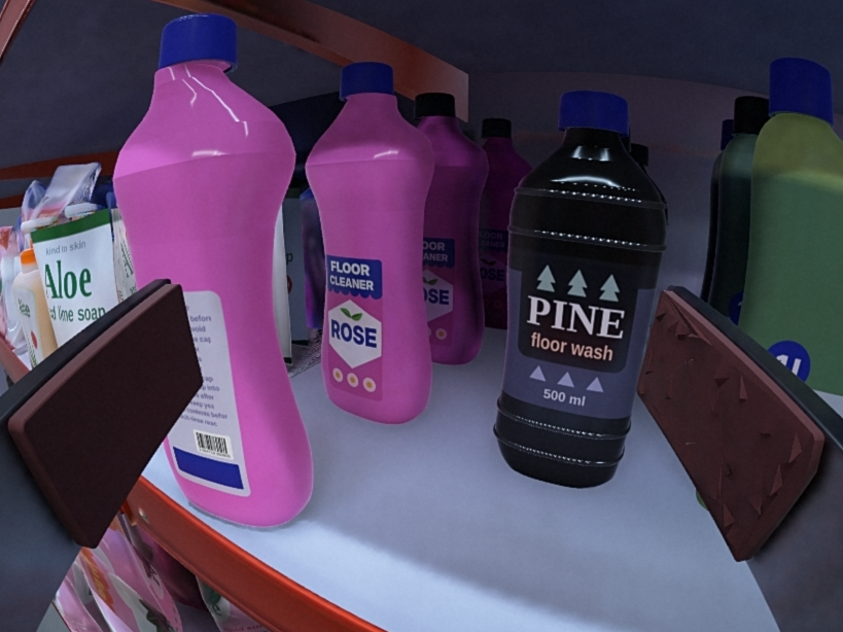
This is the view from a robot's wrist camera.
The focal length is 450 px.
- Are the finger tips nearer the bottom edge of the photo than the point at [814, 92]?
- yes
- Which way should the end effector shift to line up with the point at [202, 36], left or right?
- left
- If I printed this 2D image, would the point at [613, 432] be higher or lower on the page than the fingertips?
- lower
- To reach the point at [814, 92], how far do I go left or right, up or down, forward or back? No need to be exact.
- right 16 centimeters, up 8 centimeters, forward 8 centimeters
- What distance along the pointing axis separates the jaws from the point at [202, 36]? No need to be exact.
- 9 centimeters
